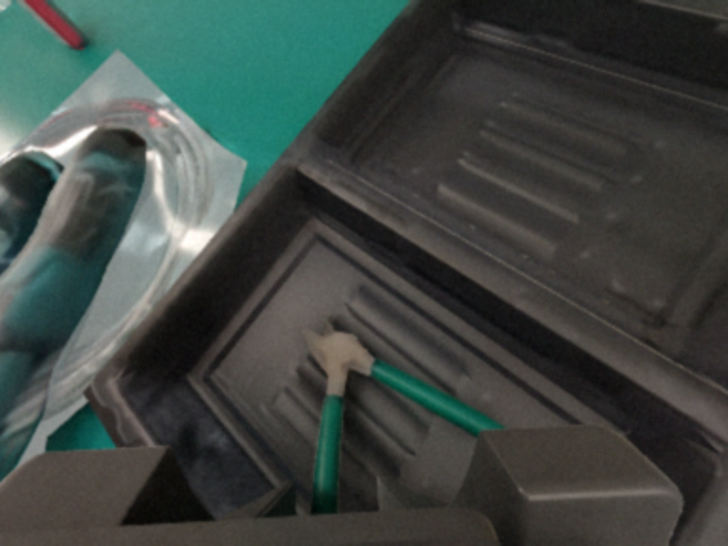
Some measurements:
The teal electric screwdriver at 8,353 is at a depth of 17.4 centimeters.
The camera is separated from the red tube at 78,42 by 34.4 centimeters.
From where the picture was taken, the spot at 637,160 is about 19.2 centimeters away.
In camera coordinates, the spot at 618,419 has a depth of 15.0 centimeters.
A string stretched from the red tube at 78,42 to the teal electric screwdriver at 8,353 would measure 35.9 centimeters.
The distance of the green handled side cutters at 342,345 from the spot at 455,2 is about 23.6 centimeters.
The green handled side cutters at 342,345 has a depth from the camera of 17.7 centimeters.
